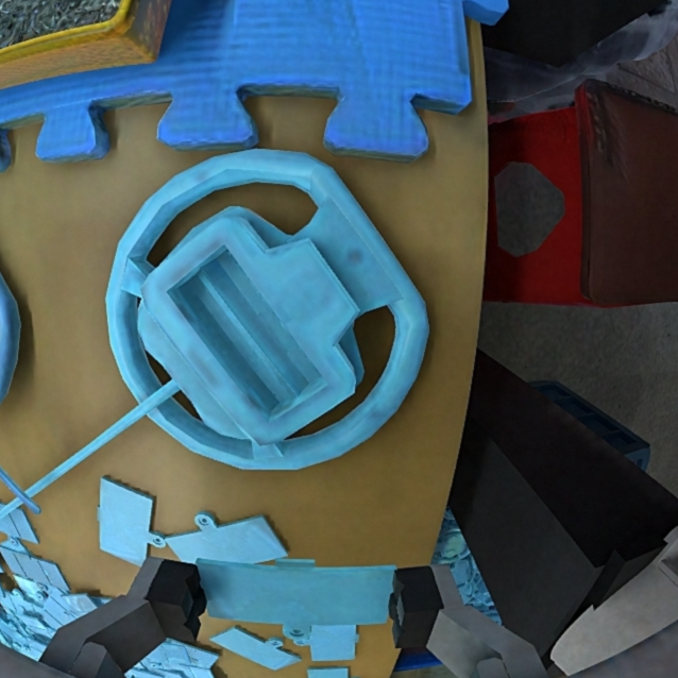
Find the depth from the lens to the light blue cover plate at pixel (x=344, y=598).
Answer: about 88 millimetres
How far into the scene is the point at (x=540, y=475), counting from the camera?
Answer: about 299 millimetres
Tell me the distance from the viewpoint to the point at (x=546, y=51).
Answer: about 346 millimetres
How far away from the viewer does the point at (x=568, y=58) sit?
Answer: about 348 millimetres
